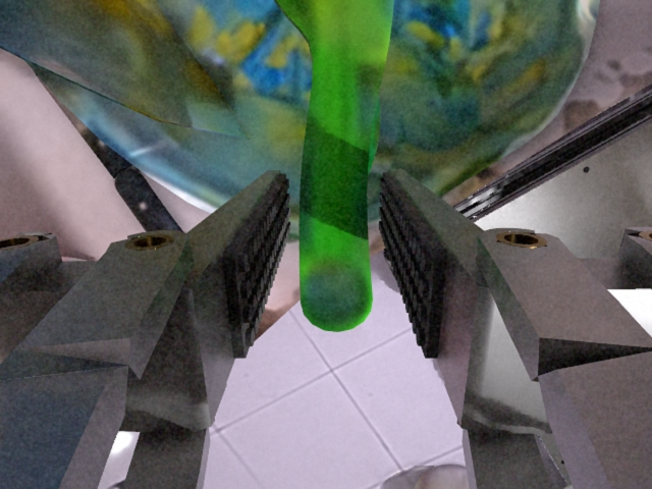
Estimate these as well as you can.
please estimate depth for the spot at pixel (x=156, y=59)
(in inches)
9.3 inches
Under 3 inches from the camera, the green spatula at pixel (x=355, y=76)? Reply YES or NO.
NO
Tell which is farther away: the spot at pixel (x=354, y=208) or the spot at pixel (x=241, y=141).
the spot at pixel (x=241, y=141)
